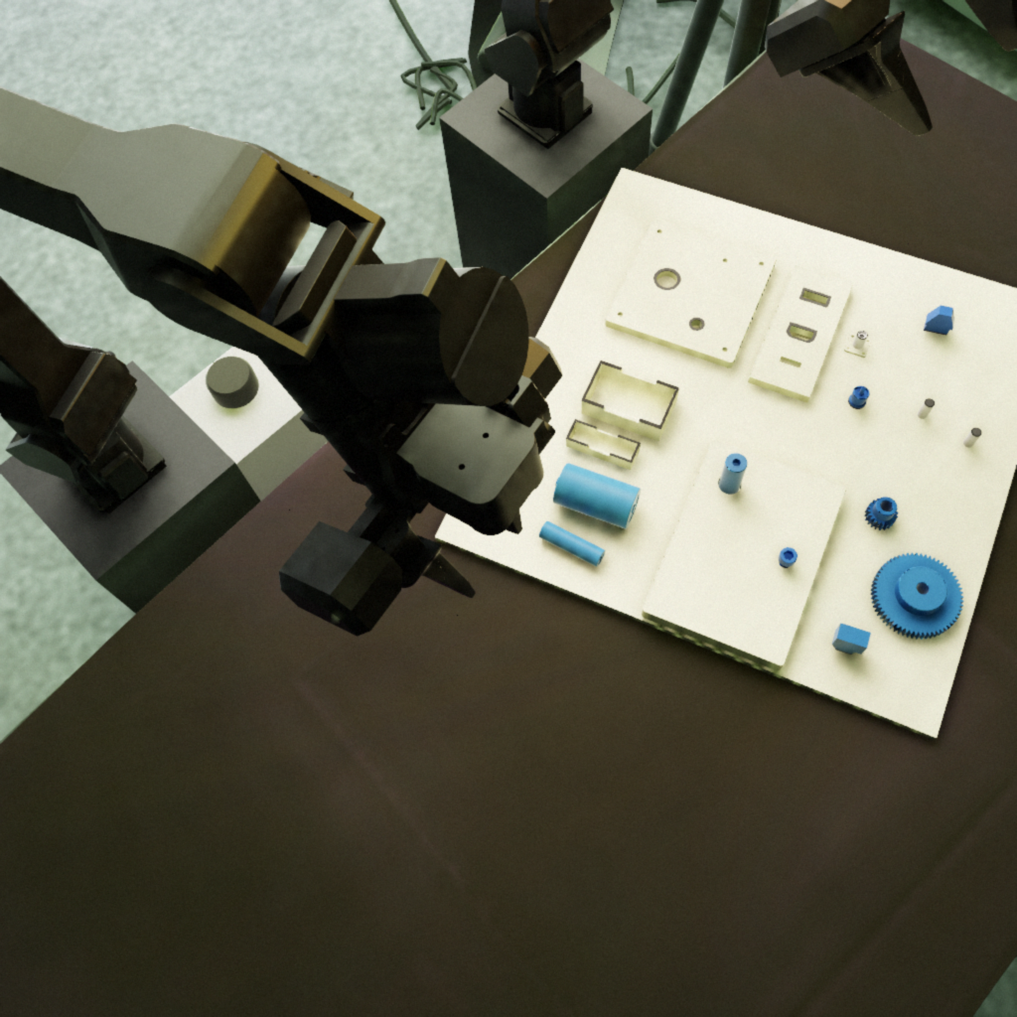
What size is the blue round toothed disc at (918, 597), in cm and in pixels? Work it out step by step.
True size ≈ 6.2 cm
Opposite edges: (880, 568), (953, 623)
Size in the image = √((953 - 880)² + (623 - 568)²) = 91 px
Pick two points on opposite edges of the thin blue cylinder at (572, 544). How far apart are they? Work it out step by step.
True size ≈ 5.1 cm
Opposite edges: (541, 528), (601, 559)
Size in the image = √((601 - 541)² + (559 - 528)²) = 68 px
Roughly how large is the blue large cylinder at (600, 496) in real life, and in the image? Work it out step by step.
True size ≈ 6.3 cm
Opposite edges: (556, 481), (635, 509)
Size in the image = √((635 - 556)² + (509 - 481)²) = 84 px
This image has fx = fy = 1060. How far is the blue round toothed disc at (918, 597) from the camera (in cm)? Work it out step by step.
Distance = focal length · true size / size in the image = 1060 · 6.2 / 91 = 72.2 cm
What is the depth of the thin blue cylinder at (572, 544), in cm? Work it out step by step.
Distance = focal length · true size / size in the image = 1060 · 5.1 / 68 = 79.5 cm
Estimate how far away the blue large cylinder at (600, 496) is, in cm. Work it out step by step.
Distance = focal length · true size / size in the image = 1060 · 6.3 / 84 = 79.5 cm
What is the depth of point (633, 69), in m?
2.02
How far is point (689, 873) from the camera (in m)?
0.71
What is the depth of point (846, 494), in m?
0.80
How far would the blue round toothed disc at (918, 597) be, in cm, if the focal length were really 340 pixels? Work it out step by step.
Distance = focal length · true size / size in the image = 340 · 6.2 / 91 = 23.2 cm
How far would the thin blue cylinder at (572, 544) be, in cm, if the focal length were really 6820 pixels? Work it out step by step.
Distance = focal length · true size / size in the image = 6820 · 5.1 / 68 = 511.5 cm
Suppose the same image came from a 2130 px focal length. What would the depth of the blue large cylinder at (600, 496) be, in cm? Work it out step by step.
Distance = focal length · true size / size in the image = 2130 · 6.3 / 84 = 159.8 cm
